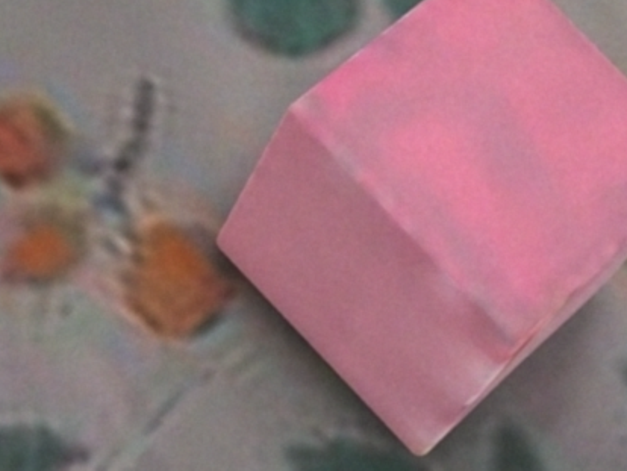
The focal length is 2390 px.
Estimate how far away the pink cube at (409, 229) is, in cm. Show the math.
True size ≈ 9.5 cm
Opposite edges: (300, 334), (599, 50)
Size in the image = sqrt((599 - 300)^2 + (334 - 50)^2) = 412 px
Depth = focal length * true size / size in the image = 2390 * 9.5 / 412 = 55.1 cm
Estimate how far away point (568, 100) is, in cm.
52.7
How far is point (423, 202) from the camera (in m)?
0.503
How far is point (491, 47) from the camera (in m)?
0.527
